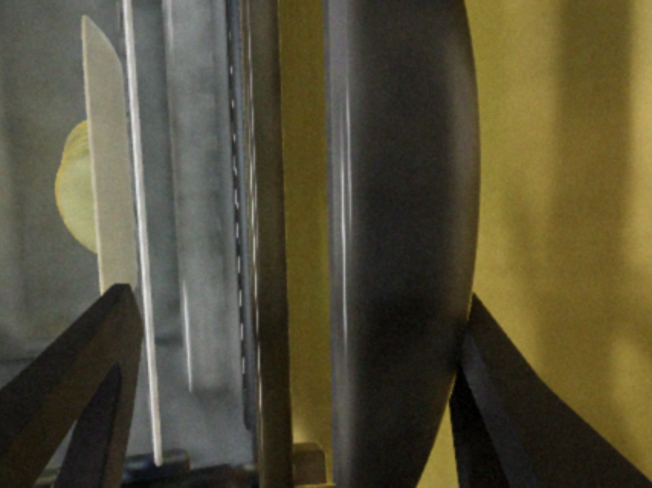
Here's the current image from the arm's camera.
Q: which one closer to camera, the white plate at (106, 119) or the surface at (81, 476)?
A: the surface at (81, 476)
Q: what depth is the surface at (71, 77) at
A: 453mm
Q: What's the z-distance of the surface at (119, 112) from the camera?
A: 294mm
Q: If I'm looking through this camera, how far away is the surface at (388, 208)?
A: 103mm
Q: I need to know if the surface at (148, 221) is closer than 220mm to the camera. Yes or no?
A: no
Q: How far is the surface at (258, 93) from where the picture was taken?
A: 102mm
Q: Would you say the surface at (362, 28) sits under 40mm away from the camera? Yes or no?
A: no
